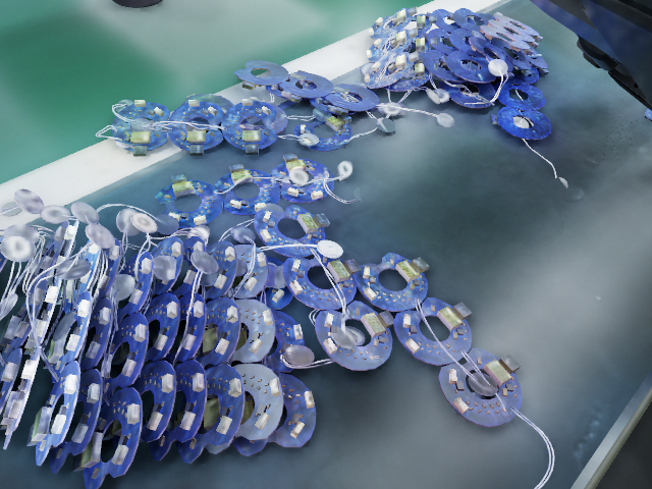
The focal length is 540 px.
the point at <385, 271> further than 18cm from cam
yes

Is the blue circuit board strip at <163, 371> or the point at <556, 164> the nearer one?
blue circuit board strip at <163, 371>

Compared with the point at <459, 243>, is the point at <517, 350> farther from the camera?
no

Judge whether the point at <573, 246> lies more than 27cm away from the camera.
yes

